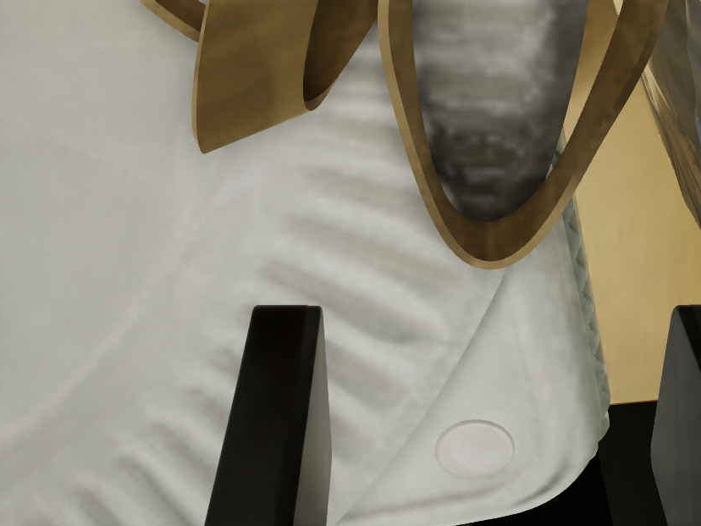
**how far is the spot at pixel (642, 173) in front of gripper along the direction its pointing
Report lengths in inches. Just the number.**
7.8

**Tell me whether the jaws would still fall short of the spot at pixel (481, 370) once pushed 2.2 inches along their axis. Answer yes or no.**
No.

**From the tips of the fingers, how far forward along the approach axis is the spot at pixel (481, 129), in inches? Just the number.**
1.3

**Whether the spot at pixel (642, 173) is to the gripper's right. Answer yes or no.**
Yes.

